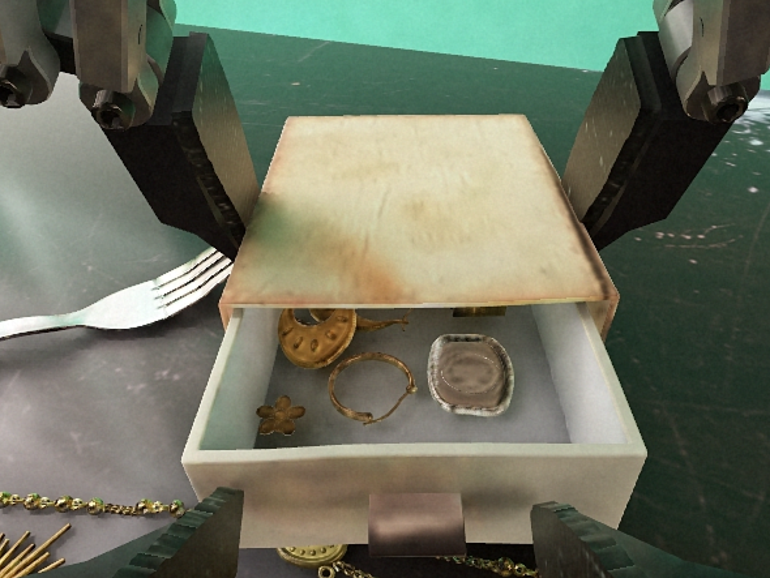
Only counting the approach direction, the gold rosary necklace at column 295, row 557 is forward of the fingertip plane by 2.9cm.
The lateral correction needed for the gold rosary necklace at column 295, row 557 is to the left.
The lateral and vertical move bringing the gripper in line with the oval disc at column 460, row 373 is 1.5cm right and 1.5cm up.
The gap from the gripper tips to the grey handled fork is around 12.4cm.
With respect to the fingers, the cream box sleeve is located on the right.
The side offset from the fingertips to the gold crescent earring at column 309, row 350 works out to 1.7cm left.
The distance between the lens and the gold crescent earring at column 309, row 350 is 12.3cm.
Along where the gripper points, the separation between its tips and pixel column 705, row 365 is 7.4cm.
